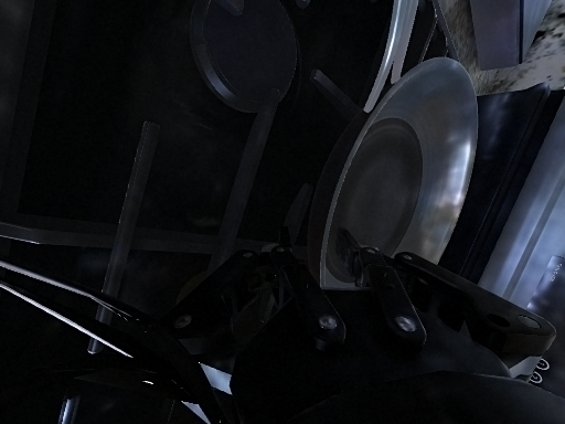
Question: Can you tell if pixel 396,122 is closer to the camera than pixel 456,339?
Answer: No

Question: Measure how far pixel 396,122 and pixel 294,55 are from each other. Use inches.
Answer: 4.8 inches

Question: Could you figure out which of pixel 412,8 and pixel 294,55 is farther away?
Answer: Pixel 294,55

